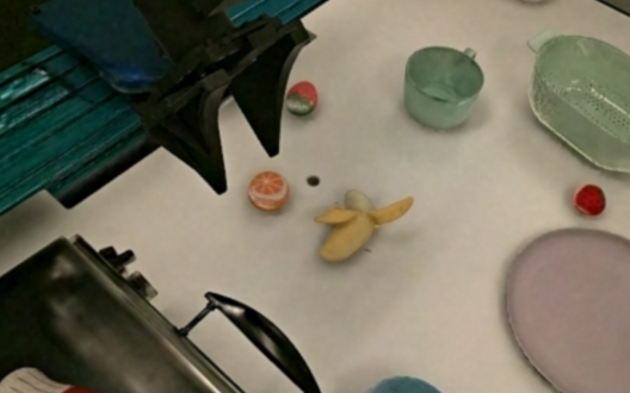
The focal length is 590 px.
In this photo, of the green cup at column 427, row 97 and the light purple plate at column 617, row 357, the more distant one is the green cup.
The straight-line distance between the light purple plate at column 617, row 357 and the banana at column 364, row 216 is 14.4 in.
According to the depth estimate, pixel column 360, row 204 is 30.9 in from the camera.
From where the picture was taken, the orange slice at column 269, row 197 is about 31.5 in away.
